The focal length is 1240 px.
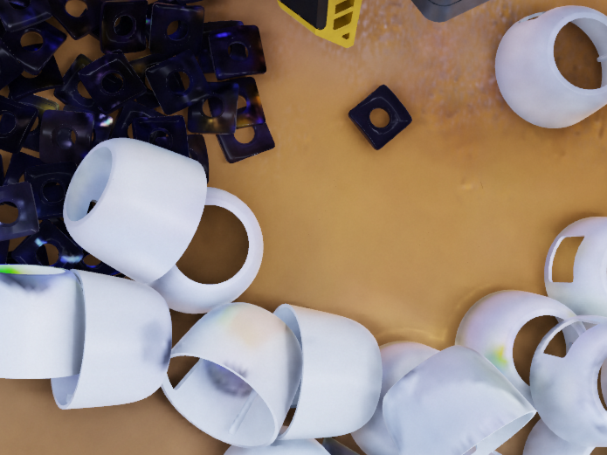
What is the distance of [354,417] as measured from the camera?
61.3 cm

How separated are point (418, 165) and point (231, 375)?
0.507ft

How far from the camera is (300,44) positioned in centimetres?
67.5

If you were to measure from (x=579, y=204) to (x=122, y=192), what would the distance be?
0.274 metres

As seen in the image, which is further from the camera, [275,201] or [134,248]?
[275,201]

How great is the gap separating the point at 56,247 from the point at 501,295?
23.9cm

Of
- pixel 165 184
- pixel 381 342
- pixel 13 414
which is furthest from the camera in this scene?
pixel 381 342

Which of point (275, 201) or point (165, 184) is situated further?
point (275, 201)

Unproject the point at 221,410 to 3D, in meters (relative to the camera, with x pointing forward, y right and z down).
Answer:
(0.642, -0.042, 0.094)

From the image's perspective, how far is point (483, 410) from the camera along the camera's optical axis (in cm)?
57.2

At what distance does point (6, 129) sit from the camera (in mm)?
631

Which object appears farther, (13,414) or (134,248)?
(13,414)

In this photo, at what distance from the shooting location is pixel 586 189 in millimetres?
709

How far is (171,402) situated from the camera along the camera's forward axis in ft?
2.071

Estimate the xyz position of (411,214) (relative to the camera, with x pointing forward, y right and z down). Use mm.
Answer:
(683, 59, -7)

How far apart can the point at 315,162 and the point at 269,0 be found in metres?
0.092

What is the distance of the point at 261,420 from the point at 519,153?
0.691 ft

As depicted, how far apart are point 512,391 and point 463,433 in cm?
3.6

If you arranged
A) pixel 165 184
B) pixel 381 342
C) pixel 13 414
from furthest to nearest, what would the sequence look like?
pixel 381 342
pixel 13 414
pixel 165 184

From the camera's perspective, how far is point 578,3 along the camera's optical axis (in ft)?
2.351

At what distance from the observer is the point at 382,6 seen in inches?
27.09

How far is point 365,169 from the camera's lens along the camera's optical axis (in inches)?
26.73

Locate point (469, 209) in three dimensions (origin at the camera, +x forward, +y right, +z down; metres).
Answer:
(0.692, 0.092, -0.010)
